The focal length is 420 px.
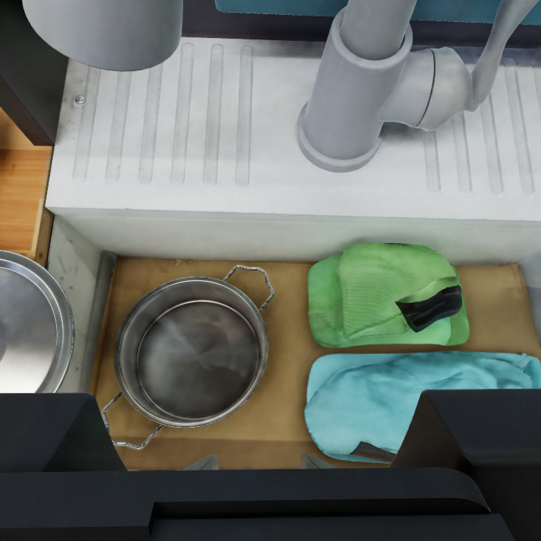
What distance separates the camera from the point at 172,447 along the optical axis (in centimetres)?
27.5

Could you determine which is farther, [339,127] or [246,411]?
[246,411]

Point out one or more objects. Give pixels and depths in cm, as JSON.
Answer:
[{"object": "silver pot", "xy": [181, 358], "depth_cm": 29.5}, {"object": "gray faucet handle", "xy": [451, 87], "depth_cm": 18.6}]

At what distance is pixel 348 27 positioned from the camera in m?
0.164

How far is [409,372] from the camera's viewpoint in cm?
27.0

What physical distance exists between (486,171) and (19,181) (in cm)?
26.6

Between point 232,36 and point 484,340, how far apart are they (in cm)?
27.2

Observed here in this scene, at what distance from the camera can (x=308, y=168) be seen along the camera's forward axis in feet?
0.787

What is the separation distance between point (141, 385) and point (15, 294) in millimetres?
107

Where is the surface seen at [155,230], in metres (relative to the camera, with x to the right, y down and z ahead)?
(-0.075, -0.026, 0.271)

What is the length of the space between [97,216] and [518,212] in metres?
0.244

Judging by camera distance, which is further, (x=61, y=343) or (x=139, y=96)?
(x=139, y=96)

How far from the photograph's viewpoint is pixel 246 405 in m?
0.285

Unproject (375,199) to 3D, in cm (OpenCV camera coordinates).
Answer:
(6.0, -4.0, 23.6)

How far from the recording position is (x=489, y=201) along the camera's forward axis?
0.238 m

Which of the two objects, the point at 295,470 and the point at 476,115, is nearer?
the point at 295,470

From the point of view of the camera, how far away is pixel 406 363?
11.00 inches

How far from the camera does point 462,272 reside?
331 millimetres
